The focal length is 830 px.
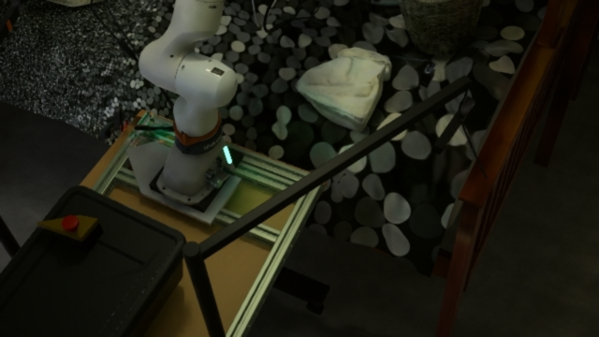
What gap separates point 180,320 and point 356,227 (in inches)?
23.45

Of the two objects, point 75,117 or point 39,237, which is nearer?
point 39,237

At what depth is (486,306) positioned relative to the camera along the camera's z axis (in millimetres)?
2854

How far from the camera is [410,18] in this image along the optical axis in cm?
238.4

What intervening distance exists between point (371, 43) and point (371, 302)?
2.993 feet

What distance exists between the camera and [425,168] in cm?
225.5

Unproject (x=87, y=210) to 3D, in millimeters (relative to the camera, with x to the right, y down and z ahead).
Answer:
(-513, 101, 2009)

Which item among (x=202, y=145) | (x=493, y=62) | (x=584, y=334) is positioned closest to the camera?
(x=202, y=145)

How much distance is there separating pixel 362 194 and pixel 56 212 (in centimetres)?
83.1

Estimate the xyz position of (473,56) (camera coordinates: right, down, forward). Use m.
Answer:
(0.497, -0.320, 2.375)

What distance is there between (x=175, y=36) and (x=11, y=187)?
161.0cm

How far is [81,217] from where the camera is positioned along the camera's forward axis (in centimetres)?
193.0

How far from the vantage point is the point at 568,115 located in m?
3.346

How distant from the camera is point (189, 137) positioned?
2098 millimetres

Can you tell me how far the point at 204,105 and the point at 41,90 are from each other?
3.138ft

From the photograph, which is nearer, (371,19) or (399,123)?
(399,123)

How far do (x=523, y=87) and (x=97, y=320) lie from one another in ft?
4.106

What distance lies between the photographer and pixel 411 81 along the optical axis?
2.406 meters

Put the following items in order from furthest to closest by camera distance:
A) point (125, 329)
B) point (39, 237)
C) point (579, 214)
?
point (579, 214), point (39, 237), point (125, 329)

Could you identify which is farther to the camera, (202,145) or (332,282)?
(332,282)

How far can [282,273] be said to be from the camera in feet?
9.191

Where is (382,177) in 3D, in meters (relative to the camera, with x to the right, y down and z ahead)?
(0.229, 0.025, 2.296)

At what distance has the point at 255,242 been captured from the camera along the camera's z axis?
2167mm
